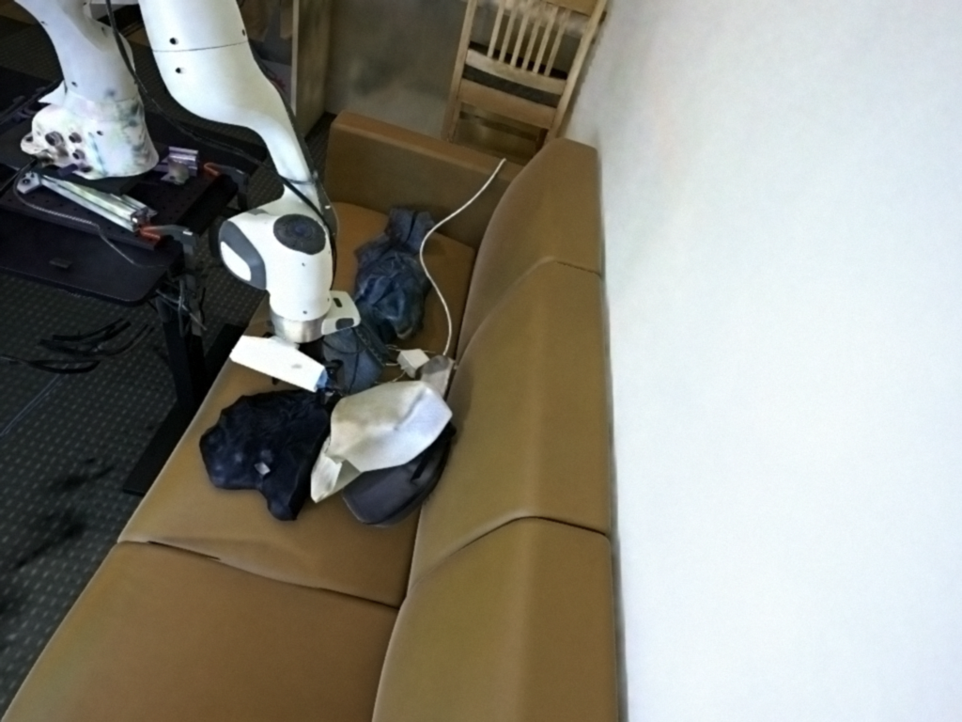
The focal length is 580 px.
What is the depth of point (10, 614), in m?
1.256
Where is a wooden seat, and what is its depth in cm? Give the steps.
Location: (470, 56)
Opposite edges: (457, 56), (575, 81)
Apparent size = sqrt((575 - 457)^2 + (81 - 56)^2) = 121 px
True size: about 47.3 cm
Depth = focal length * true size / apparent size = 580 * 47.3 / 121 = 226.7 cm
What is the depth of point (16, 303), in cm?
178.8
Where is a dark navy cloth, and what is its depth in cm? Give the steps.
Location: (281, 417)
Opposite edges: (243, 489), (290, 390)
Apparent size = sqrt((290 - 243)^2 + (489 - 390)^2) = 110 px
True size: about 22.7 cm
Depth = focal length * true size / apparent size = 580 * 22.7 / 110 = 119.7 cm
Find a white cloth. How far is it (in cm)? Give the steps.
Location: (364, 431)
Opposite edges: (318, 455), (443, 400)
Apparent size = sqrt((443 - 318)^2 + (455 - 400)^2) = 137 px
True size: about 25.2 cm
Depth = focal length * true size / apparent size = 580 * 25.2 / 137 = 106.7 cm
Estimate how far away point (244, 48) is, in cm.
70.3
